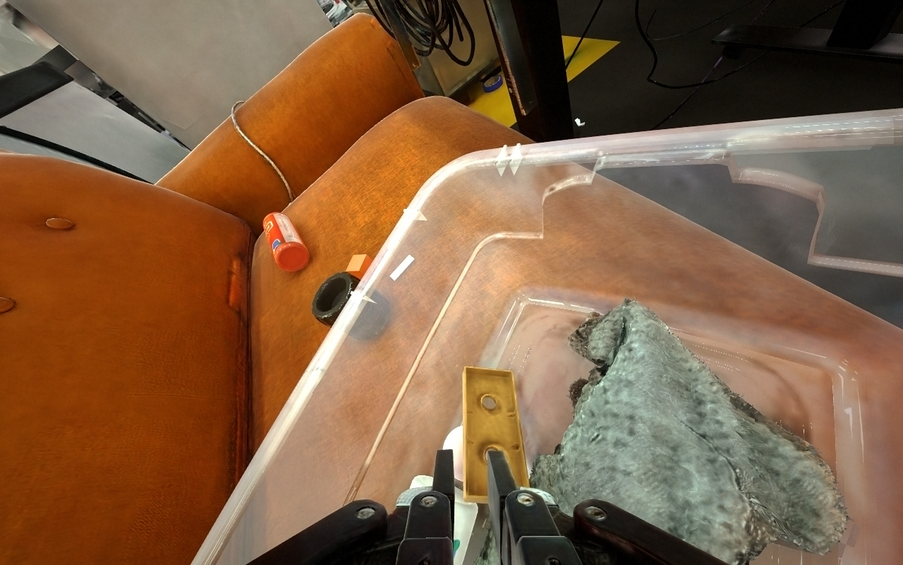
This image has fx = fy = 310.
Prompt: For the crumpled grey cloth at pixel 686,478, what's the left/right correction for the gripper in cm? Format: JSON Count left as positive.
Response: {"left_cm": -10.5}

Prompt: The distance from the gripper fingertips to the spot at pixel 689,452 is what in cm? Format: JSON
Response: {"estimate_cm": 11.2}

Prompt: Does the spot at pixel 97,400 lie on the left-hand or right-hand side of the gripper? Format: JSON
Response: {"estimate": "left"}

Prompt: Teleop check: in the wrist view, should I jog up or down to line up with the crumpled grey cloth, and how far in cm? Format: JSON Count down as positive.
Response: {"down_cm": 0.8}

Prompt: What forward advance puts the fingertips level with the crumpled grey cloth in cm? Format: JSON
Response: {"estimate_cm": 1.5}

